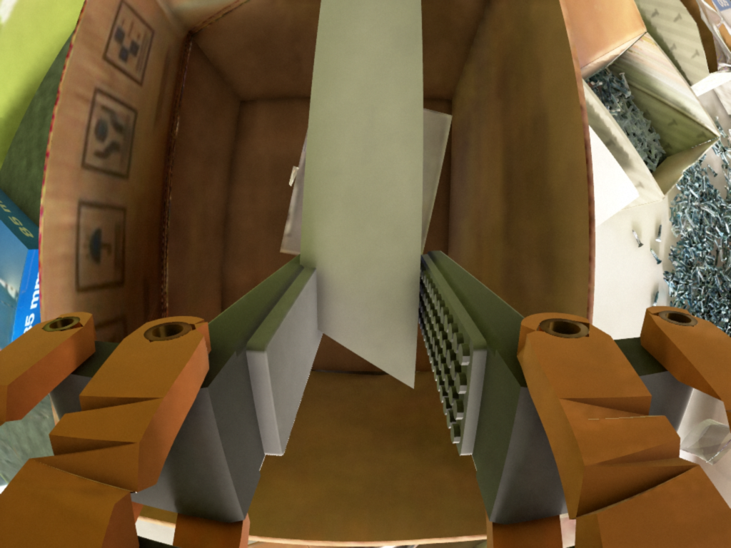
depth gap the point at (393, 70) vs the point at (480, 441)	4.5 centimetres.
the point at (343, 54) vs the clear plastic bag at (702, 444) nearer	The point at (343, 54).
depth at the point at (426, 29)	22.6 centimetres.
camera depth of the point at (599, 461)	1.8 centimetres.
